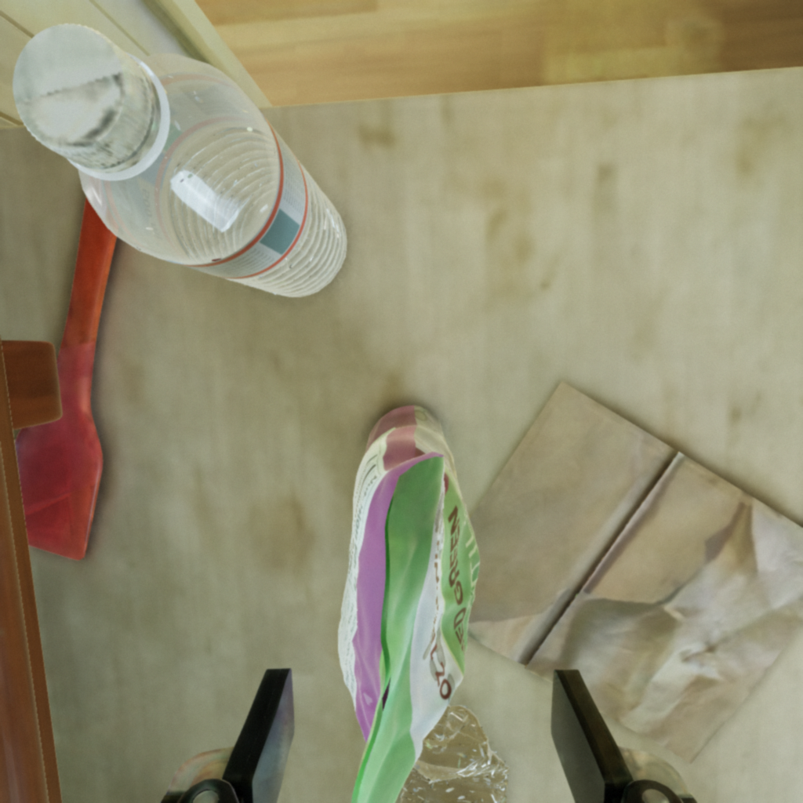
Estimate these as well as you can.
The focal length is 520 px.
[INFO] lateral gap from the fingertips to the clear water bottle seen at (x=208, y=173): Left 6.2 cm
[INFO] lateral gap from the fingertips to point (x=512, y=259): Right 5.9 cm
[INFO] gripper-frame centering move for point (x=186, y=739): Left 15.4 cm / down 17.8 cm
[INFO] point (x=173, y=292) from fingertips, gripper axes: Left 14.7 cm / up 12.4 cm / forward 18.6 cm
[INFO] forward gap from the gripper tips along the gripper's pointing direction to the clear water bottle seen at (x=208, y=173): 1.8 cm
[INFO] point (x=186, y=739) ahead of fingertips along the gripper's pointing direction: 17.5 cm
